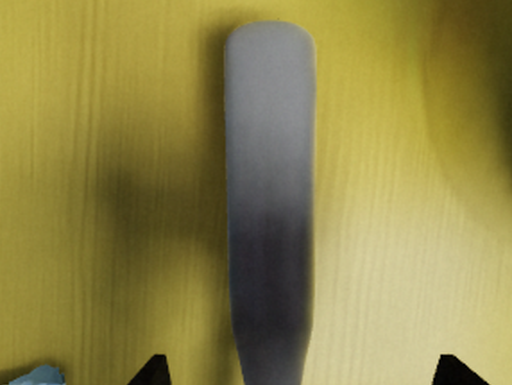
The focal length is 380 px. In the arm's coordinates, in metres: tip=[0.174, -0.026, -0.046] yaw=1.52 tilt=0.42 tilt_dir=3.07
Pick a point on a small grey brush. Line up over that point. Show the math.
Small grey brush: pixel (273, 310)
Where the gripper would land: (292, 311)
Gap right in the image ≈ -0.007 m
Gap up in the image ≈ 0.001 m
Image right, in the arm's axes = (cos(yaw), sin(yaw)) = (cos(1.52), sin(1.52)) = (0.051, 0.999)
Image up, in the arm's axes = (-sin(yaw), cos(yaw)) = (-0.999, 0.051)
Move = gap right × image right + gap up × image up = -0.007 × (0.051, 0.999) + 0.001 × (-0.999, 0.051) = (-0.001, -0.007) m
Goal = tip + move = (0.174, -0.026) + (-0.001, -0.007) = (0.173, -0.033) m
Distance to move = √((-0.001)² + (-0.007)²) = 0.007 m
Lined up before the move (within 0.02 m)? 0.007 < 0.02, so yes
